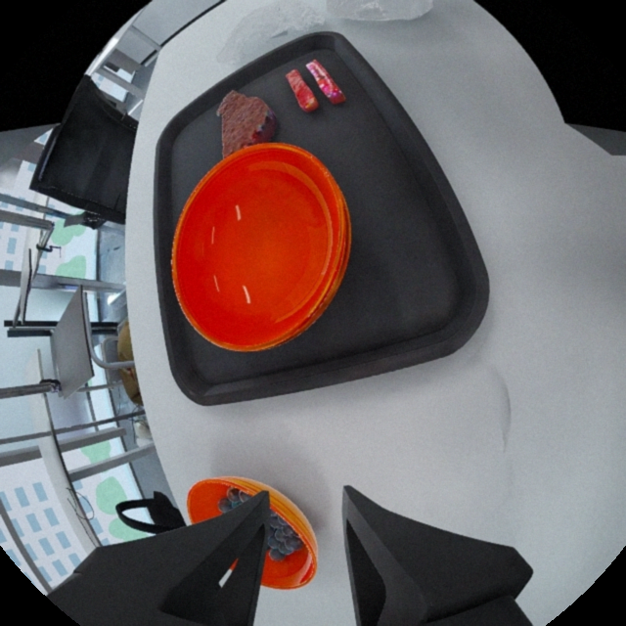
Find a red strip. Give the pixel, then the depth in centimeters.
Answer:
(321, 75), 21.3 centimeters

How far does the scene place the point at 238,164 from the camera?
0.623 feet

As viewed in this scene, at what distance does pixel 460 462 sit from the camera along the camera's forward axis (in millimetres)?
177

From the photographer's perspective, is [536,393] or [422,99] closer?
[536,393]

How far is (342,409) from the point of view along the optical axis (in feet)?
0.71

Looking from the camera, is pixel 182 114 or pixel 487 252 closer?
pixel 487 252

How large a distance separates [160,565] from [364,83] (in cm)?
34.4

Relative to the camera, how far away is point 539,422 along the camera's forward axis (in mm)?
153

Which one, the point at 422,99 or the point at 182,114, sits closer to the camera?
the point at 422,99

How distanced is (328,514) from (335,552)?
60 mm

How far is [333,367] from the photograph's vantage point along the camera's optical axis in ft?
0.66

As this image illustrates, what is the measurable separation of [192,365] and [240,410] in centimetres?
7.6

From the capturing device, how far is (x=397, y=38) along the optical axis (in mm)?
199

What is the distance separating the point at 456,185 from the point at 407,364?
0.503 feet

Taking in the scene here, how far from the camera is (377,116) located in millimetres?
208

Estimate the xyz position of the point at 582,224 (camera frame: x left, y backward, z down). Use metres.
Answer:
(-0.234, -0.139, -0.077)

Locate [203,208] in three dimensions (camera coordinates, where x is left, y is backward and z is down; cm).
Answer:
(9.7, -21.3, -9.2)

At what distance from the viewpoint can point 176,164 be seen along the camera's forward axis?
31.4cm
